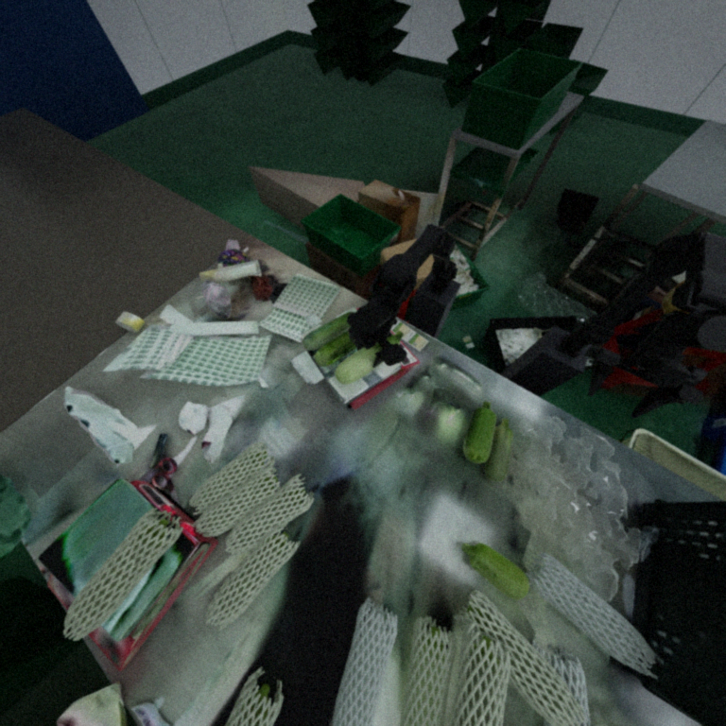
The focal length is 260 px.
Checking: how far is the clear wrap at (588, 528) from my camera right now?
2 feet
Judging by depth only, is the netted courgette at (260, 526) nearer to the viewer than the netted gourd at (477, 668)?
No
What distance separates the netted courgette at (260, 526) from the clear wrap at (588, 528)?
3 feet
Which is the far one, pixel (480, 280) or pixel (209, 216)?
Pixel (480, 280)
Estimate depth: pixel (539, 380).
4 feet
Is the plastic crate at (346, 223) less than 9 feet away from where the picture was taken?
Yes
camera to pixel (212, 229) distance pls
4 feet
